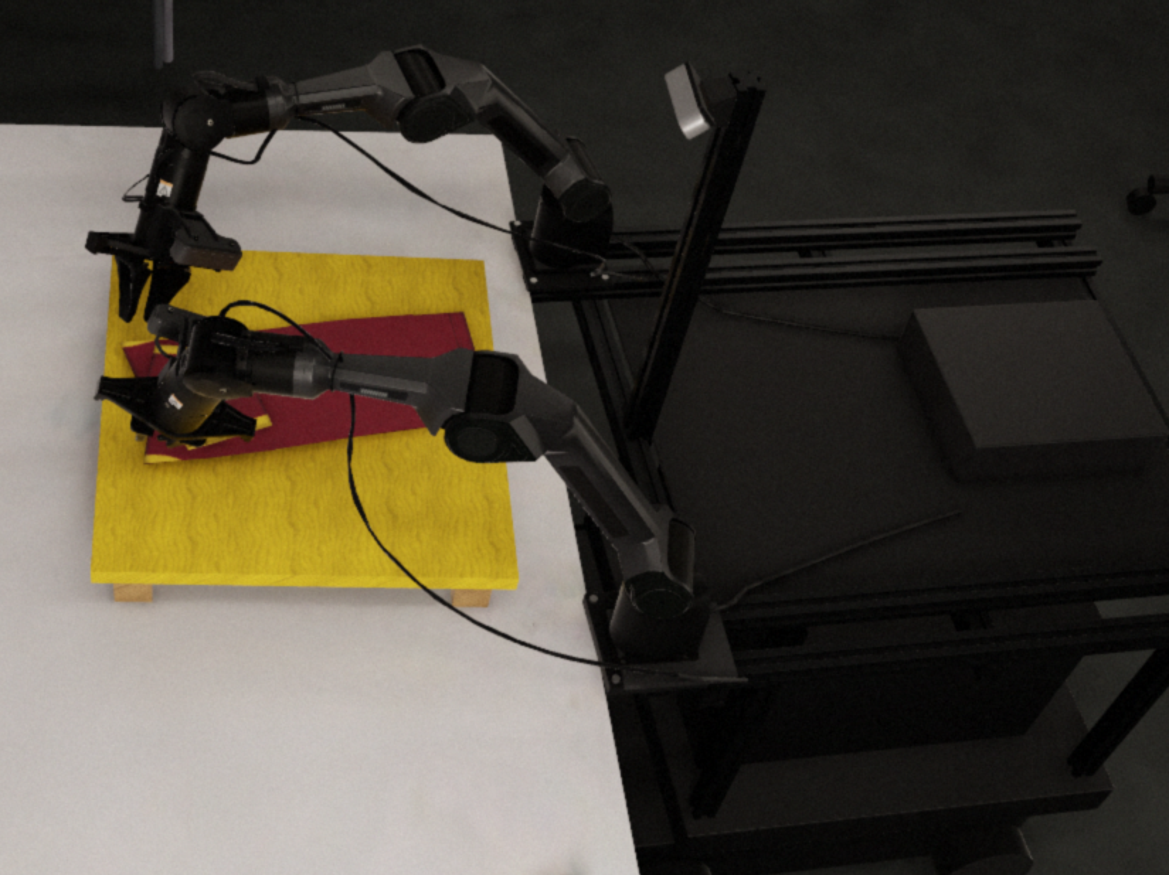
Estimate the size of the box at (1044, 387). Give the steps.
True size ≈ 27.6 cm
Edges: (917, 397), (1141, 381)
Size in pixels = √((1141 - 917)² + (397 - 381)²) = 225 px
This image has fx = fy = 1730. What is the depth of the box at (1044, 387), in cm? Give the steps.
Distance from the camera = focal length · true size / size in pixels = 1730 · 27.6 / 225 = 212.2 cm
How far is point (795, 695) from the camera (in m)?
2.268
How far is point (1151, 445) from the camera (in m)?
2.115
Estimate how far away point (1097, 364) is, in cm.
216.2
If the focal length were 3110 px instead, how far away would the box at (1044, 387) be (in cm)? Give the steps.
Distance from the camera = focal length · true size / size in pixels = 3110 · 27.6 / 225 = 381.5 cm
